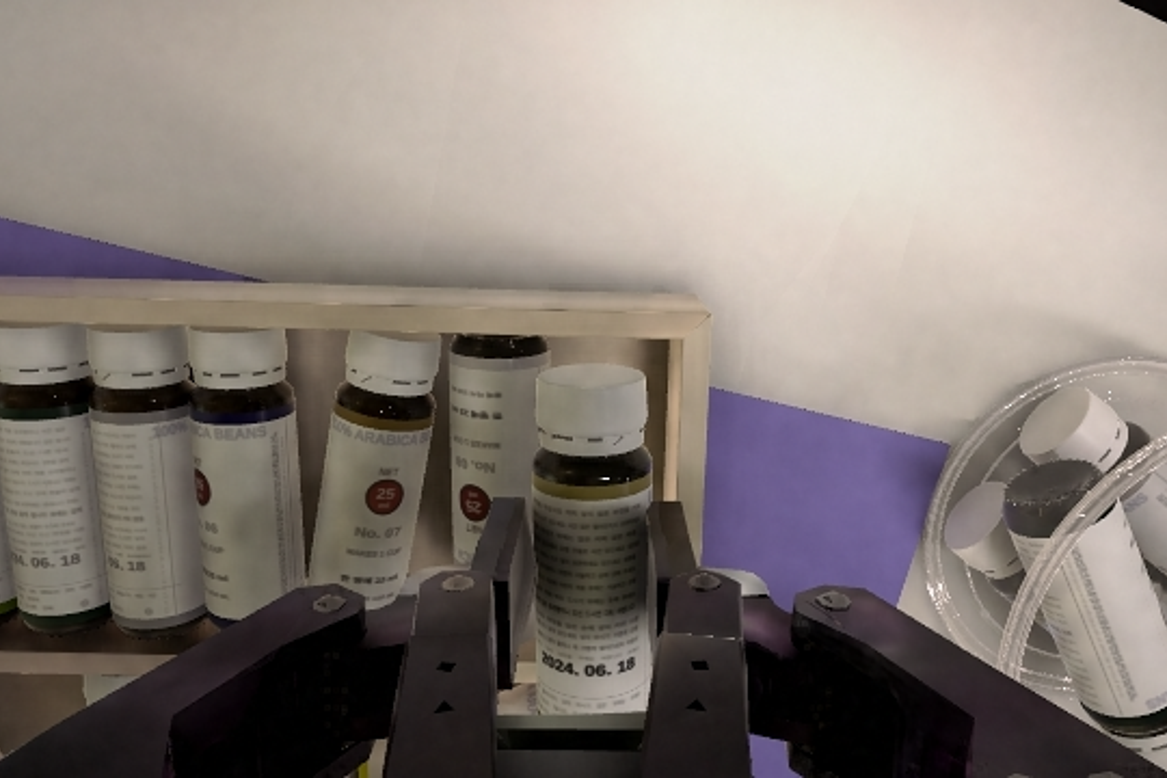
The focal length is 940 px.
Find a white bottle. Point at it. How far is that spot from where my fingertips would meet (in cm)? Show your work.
Where the fingertips would meet: at (593, 545), depth ≈ 19.2 cm
White bottle: at (46, 435), depth ≈ 21.9 cm
Ahead = object depth - fingertip depth = 21.9 - 19.2 = 2.7 cm
Right of the fingertips ≈ -12.8 cm
Down from the fingertips ≈ -2.1 cm
Distance = √(ahead² + right² + down²) = √(2.7² + (-12.8)² + (-2.1)²) = 13.2 cm
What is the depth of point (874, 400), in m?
0.245
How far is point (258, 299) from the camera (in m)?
0.212
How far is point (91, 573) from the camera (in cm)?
23.2
